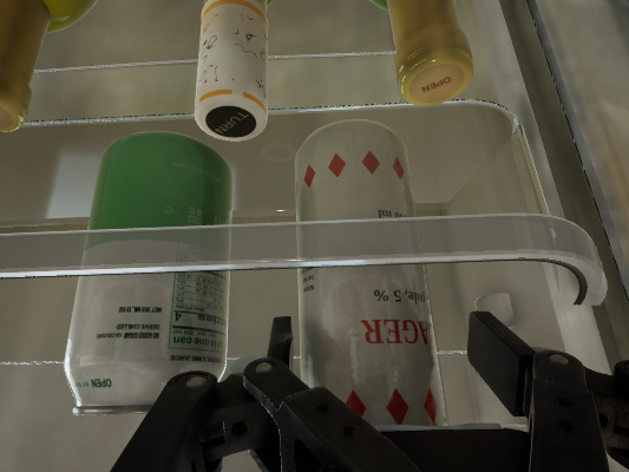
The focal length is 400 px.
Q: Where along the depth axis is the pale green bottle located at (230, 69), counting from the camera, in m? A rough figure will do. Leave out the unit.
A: 0.15
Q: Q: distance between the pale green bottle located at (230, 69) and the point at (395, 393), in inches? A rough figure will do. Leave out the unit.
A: 5
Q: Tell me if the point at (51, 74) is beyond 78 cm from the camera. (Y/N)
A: N
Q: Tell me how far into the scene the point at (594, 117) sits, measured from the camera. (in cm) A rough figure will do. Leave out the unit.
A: 32
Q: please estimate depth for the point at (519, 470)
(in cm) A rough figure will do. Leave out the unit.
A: 8
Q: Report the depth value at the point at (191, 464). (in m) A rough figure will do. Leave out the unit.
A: 0.09
